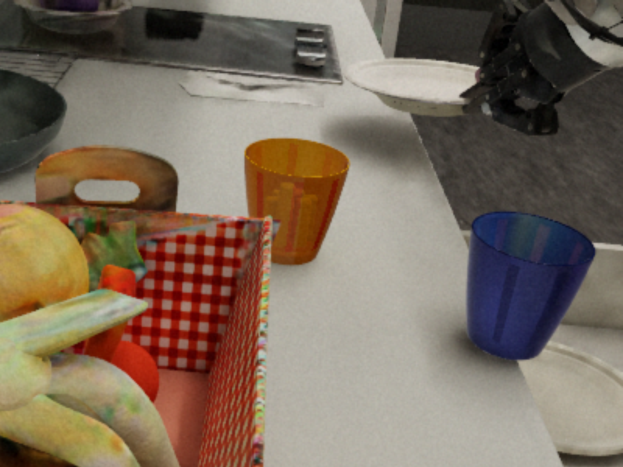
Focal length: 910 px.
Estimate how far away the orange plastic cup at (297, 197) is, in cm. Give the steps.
Real size ≈ 10.1 cm
Endpoints: (297, 138), (297, 264)
Apparent size = 264 − 138 = 126 px
Depth = focal length × real size / apparent size = 910 × 10.1 / 126 = 72.9 cm
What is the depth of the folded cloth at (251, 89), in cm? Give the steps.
Real size ≈ 17.5 cm
Endpoints: (177, 81), (323, 97)
Apparent size = √((323 − 177)² + (97 − 81)²) = 147 px
Depth = focal length × real size / apparent size = 910 × 17.5 / 147 = 108.3 cm
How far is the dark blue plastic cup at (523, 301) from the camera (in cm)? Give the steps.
Real size ≈ 10.1 cm
Endpoints: (515, 361), (536, 215)
Apparent size = √((536 − 515)² + (361 − 215)²) = 148 px
Depth = focal length × real size / apparent size = 910 × 10.1 / 148 = 62.1 cm
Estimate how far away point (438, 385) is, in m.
0.571
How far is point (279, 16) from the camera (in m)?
1.459
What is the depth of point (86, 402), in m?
0.386
